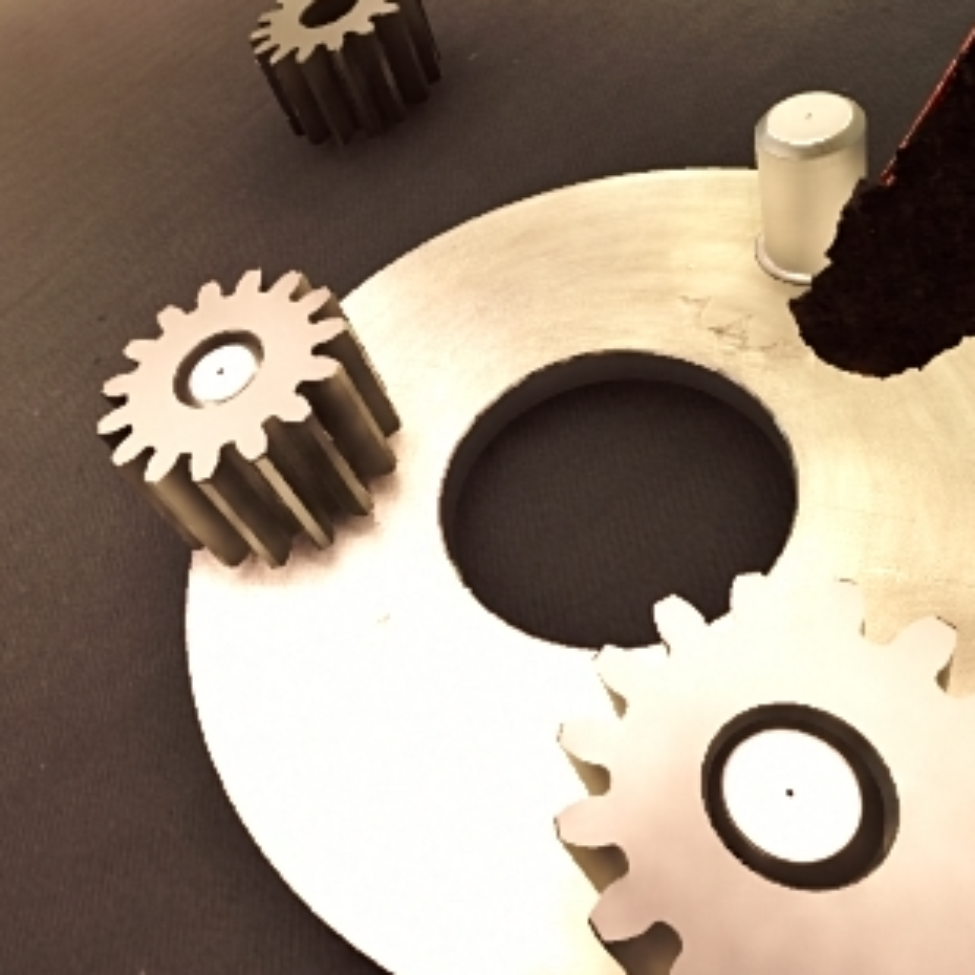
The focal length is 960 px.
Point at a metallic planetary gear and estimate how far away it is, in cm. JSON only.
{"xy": [366, 67], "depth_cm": 22.7}
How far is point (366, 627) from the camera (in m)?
0.139
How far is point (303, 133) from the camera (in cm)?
24.6
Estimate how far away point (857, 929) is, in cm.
7.5
